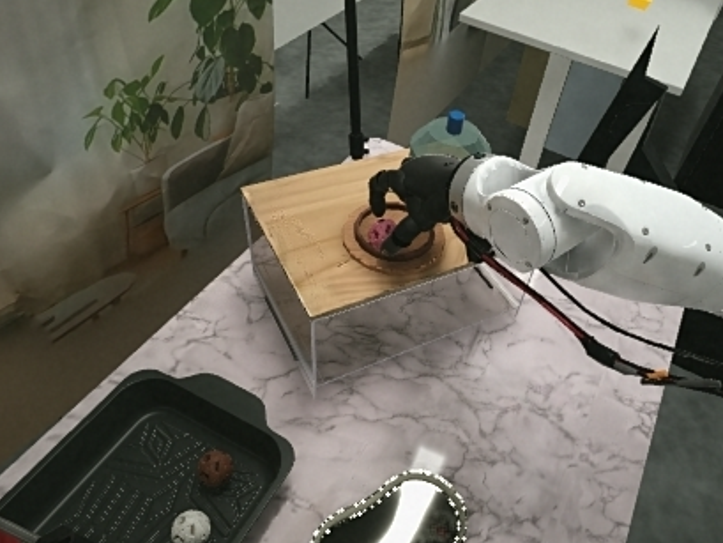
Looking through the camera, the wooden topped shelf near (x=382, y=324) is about 86 centimeters away.
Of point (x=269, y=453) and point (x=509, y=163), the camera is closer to point (x=509, y=163).
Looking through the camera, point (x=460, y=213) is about 57 centimeters away.
